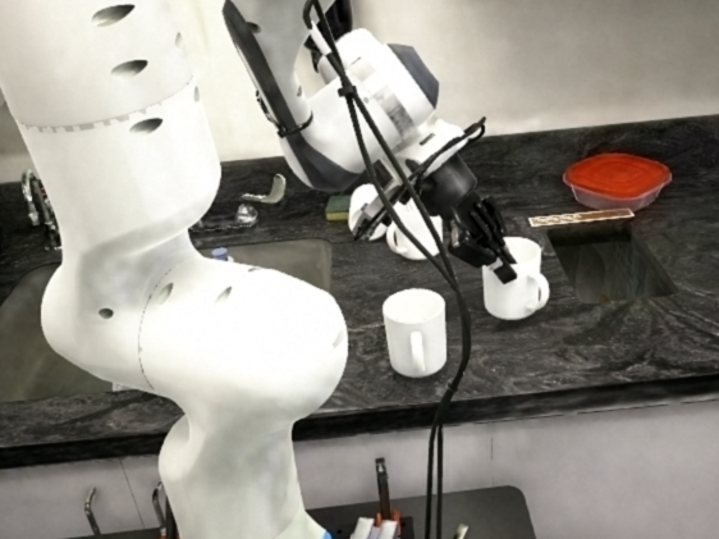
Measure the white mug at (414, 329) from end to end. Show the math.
Actual size ~ 11.2 cm
Edges: (413, 289), (416, 377)
Apparent size = sqrt((416 - 413)**2 + (377 - 289)**2) = 88 px
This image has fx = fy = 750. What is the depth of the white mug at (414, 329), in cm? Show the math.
Distance = focal length * actual size / apparent size = 750 * 11.2 / 88 = 95.5 cm
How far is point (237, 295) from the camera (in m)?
0.516
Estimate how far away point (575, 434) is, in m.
0.966
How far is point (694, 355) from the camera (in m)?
0.949
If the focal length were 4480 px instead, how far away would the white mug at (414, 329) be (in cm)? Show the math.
Distance = focal length * actual size / apparent size = 4480 * 11.2 / 88 = 570.2 cm
